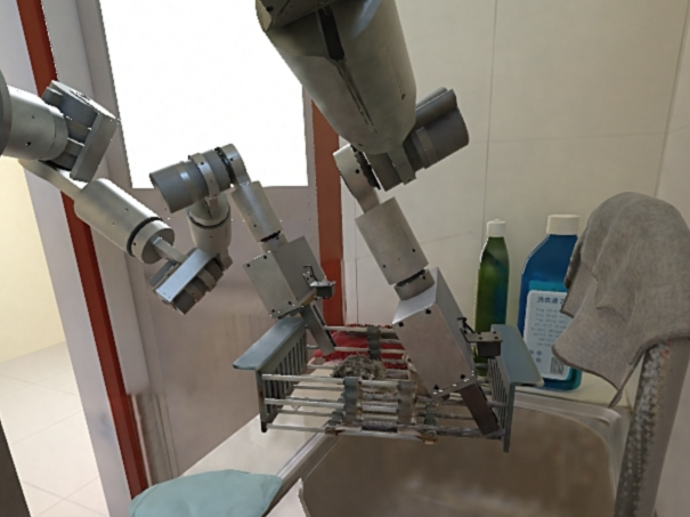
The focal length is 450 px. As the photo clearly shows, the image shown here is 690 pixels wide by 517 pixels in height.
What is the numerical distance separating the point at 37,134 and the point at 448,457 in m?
0.909

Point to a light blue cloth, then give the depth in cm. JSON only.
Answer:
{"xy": [218, 493], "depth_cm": 45.7}

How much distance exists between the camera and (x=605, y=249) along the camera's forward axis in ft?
1.038

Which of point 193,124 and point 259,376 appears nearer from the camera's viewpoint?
point 259,376

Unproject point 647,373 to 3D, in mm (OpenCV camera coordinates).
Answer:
(186, 72, 263)

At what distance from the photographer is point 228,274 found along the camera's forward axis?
1.209 m

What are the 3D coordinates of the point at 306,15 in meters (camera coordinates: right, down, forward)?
(-0.018, -0.118, 0.249)

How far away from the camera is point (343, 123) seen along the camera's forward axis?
0.323 meters

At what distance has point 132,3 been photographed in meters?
1.207

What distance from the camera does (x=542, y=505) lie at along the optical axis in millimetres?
657

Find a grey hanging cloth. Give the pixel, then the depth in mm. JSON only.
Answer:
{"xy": [614, 316], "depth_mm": 299}

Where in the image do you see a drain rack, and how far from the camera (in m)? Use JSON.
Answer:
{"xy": [273, 371], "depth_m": 0.561}

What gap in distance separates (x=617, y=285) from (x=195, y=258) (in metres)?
0.750

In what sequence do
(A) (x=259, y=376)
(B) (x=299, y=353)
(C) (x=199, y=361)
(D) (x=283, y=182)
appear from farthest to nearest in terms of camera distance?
(C) (x=199, y=361) > (D) (x=283, y=182) > (B) (x=299, y=353) > (A) (x=259, y=376)

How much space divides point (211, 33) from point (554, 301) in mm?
944

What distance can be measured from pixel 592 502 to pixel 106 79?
141.4 cm

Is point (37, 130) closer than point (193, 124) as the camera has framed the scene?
Yes

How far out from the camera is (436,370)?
39.6 centimetres

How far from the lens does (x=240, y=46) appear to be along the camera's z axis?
3.583ft

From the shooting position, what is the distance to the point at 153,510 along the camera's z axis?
44.5 cm

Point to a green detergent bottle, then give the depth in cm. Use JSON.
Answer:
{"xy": [492, 265], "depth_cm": 72.3}
